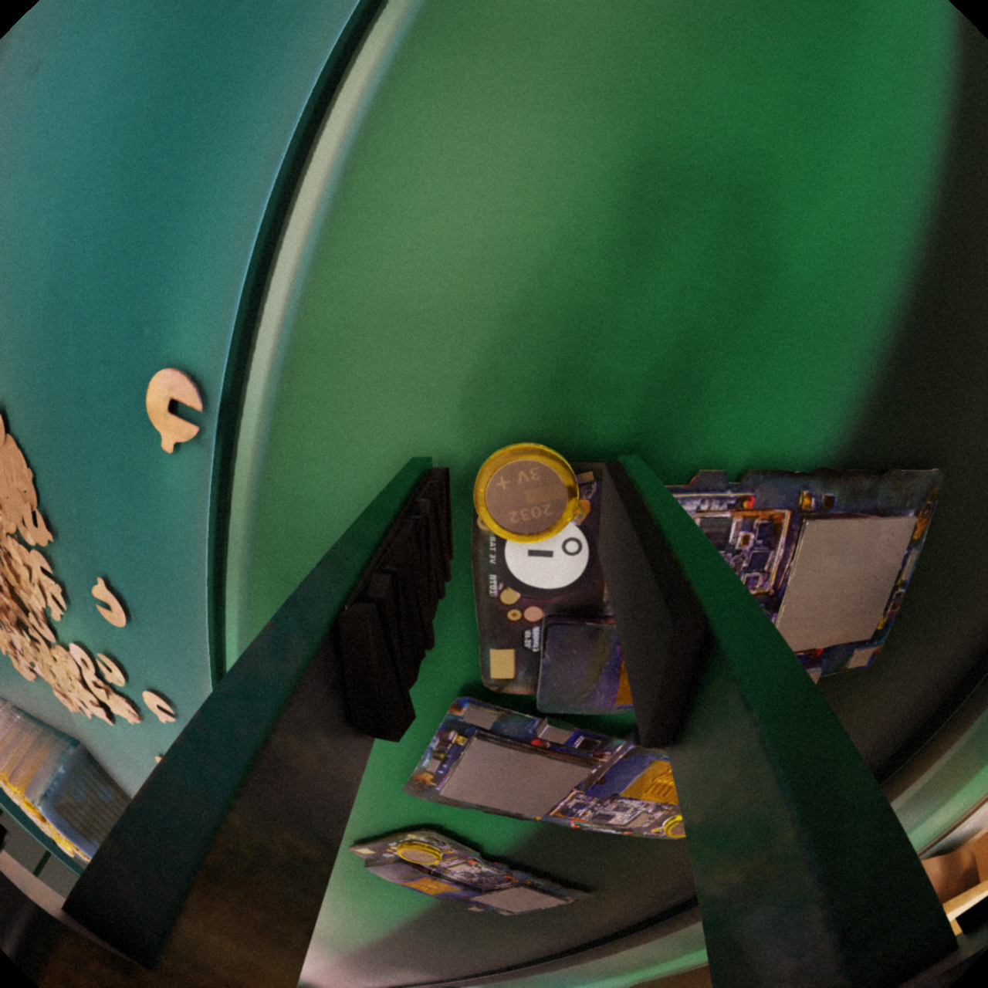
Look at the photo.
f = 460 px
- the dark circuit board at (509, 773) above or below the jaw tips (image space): below
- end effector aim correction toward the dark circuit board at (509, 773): 0.1 centimeters left, 9.7 centimeters down
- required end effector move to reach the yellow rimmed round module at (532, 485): 0.1 centimeters right, 0.3 centimeters up, 0.6 centimeters forward
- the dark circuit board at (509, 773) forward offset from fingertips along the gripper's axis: 0.7 centimeters
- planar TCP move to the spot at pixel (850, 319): 7.4 centimeters right, 4.2 centimeters up
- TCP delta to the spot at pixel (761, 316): 4.9 centimeters right, 3.9 centimeters up, 1.4 centimeters forward
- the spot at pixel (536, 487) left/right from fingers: 0.2 centimeters right
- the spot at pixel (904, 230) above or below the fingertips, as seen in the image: above
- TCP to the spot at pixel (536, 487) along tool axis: 0.5 centimeters
